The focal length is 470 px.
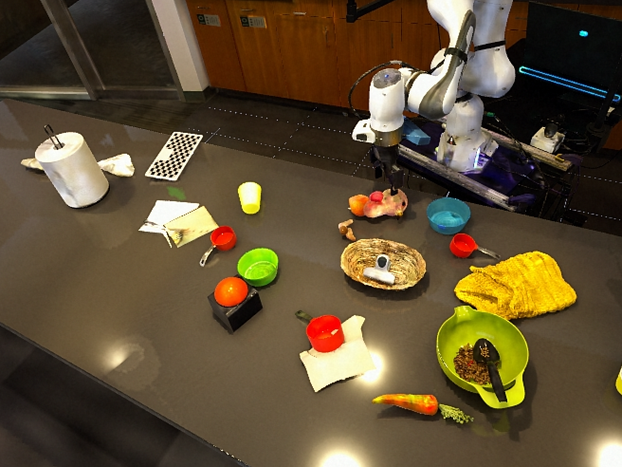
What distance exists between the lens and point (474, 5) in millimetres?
1335

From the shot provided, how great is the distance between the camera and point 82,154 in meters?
1.588

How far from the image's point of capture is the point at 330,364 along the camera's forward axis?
3.692 ft

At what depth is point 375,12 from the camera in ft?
9.451

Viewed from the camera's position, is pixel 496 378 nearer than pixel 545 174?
Yes

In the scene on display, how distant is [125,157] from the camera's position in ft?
6.107

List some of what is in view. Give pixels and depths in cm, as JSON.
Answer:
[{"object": "black box", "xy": [228, 295], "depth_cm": 119.0}, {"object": "wicker basket", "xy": [413, 279], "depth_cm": 125.6}, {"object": "yellow knitted cloth", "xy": [517, 290], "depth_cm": 117.3}, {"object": "red measuring cup", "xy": [224, 242], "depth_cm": 147.1}, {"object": "orange pink plush toy", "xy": [361, 202], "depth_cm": 142.9}, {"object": "green mixing bowl", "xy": [495, 332], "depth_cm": 111.1}]

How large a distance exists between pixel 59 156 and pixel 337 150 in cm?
201.9

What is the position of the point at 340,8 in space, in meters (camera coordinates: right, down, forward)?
(0.182, -1.390, 2.959)

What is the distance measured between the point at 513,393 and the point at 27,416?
7.119ft

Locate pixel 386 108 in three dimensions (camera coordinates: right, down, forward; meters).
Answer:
(0.184, -0.305, 1.173)

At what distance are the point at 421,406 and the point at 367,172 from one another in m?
2.194

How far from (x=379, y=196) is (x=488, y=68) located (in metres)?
0.466

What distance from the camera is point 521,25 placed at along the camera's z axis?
2564 mm

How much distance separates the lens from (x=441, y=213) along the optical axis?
1.448 meters

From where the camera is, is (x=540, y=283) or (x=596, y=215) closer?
(x=540, y=283)

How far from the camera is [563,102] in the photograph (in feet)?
6.111
